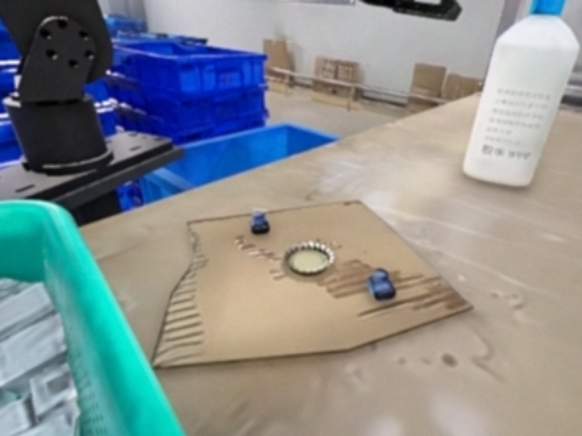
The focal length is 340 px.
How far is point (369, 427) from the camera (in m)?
0.139
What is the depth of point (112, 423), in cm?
8.6
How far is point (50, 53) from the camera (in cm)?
25.9
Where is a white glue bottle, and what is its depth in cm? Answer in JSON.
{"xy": [506, 106], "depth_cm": 33.5}
